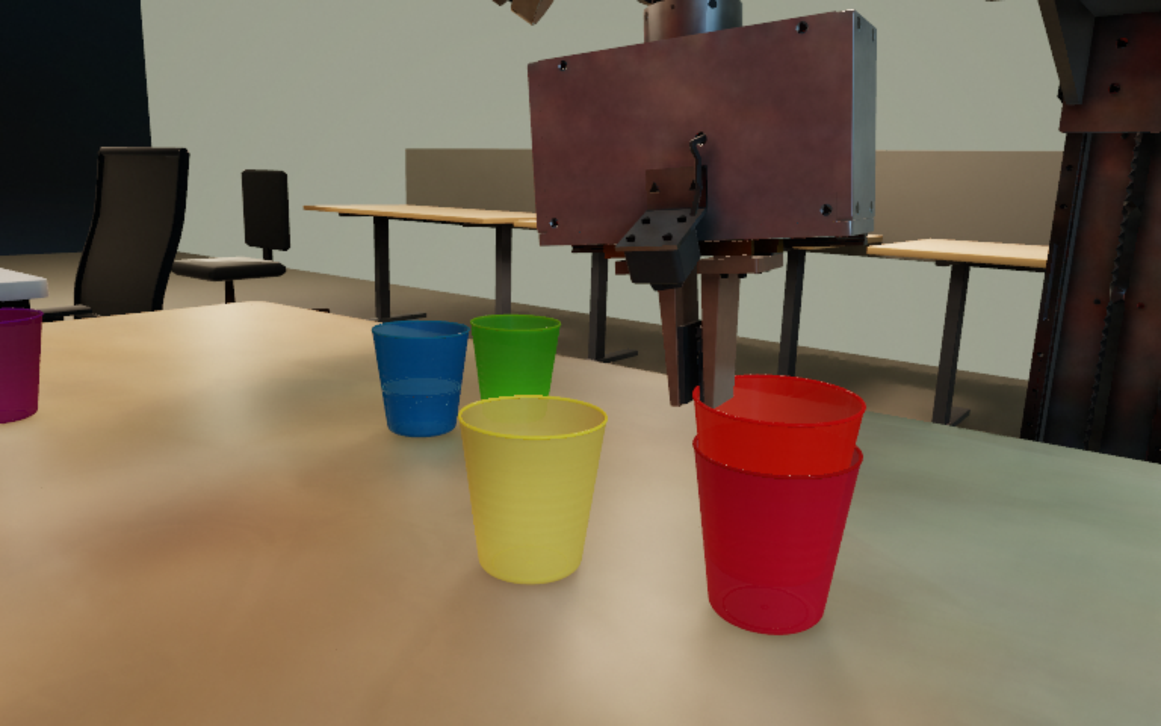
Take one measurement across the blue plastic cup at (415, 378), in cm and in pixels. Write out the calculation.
True size ≈ 6.2 cm
Edge pixels: (379, 378), (462, 378)
Size in pixels = 462 - 379 = 83 px
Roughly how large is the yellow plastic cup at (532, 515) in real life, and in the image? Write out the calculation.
True size ≈ 10.2 cm
Edge pixels: (532, 395), (532, 583)
Size in pixels = 583 - 395 = 188 px
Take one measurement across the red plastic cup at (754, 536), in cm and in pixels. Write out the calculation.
True size ≈ 6.1 cm
Edge pixels: (701, 533), (840, 541)
Size in pixels = √((840 - 701)² + (541 - 533)²) = 139 px
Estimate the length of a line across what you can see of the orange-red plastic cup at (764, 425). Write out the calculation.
True size ≈ 6.8 cm
Edge pixels: (697, 425), (860, 425)
Size in pixels = 860 - 697 = 163 px
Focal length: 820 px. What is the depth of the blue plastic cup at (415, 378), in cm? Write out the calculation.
Distance = focal length × true size / size in pixels = 820 × 6.2 / 83 = 61.3 cm
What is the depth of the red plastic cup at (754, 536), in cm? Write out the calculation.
Distance = focal length × true size / size in pixels = 820 × 6.1 / 139 = 36.0 cm
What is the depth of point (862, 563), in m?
0.445
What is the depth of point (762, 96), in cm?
32.3
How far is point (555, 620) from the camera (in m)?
0.377
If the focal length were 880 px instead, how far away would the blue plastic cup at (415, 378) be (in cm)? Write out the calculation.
Distance = focal length × true size / size in pixels = 880 × 6.2 / 83 = 65.7 cm
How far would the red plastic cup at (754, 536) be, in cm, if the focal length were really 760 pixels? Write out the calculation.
Distance = focal length × true size / size in pixels = 760 × 6.1 / 139 = 33.4 cm
